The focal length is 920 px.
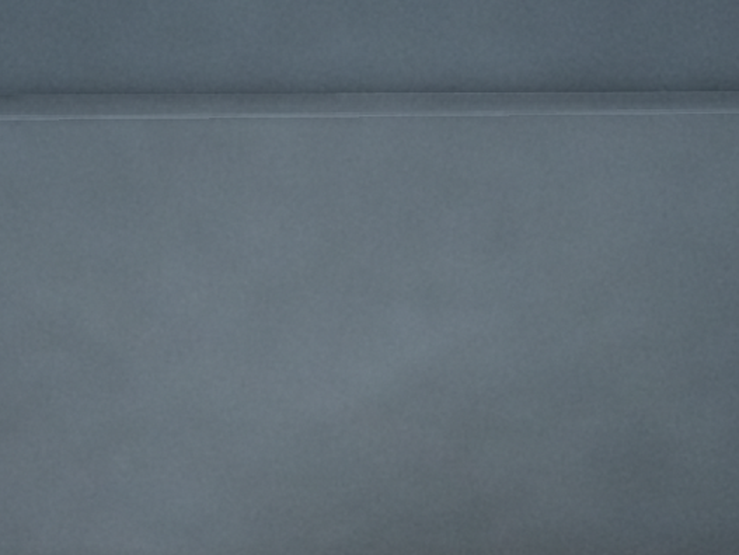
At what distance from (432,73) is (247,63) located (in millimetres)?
11

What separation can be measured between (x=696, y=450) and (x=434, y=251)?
24 millimetres

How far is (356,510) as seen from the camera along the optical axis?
0.07 metres

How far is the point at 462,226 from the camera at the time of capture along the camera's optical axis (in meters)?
0.06

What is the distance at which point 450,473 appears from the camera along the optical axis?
0.210 ft

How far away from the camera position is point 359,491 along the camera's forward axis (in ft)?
0.21

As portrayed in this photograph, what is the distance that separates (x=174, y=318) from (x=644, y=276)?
0.03 m

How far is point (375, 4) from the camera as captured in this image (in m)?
0.05

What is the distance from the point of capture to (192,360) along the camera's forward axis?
0.06m

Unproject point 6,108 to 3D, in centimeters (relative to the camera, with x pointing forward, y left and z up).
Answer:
(5.1, 2.1, 1.0)

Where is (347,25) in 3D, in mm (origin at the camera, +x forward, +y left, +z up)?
(53, 1, 14)

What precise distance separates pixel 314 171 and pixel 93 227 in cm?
1.3

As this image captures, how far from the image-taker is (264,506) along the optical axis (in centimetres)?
6.4

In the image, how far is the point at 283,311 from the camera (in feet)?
0.19

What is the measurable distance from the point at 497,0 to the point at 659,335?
0.02 m

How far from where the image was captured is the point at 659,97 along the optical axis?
0.187 ft

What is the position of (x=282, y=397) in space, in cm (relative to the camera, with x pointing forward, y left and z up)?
(6.0, 0.6, -0.8)
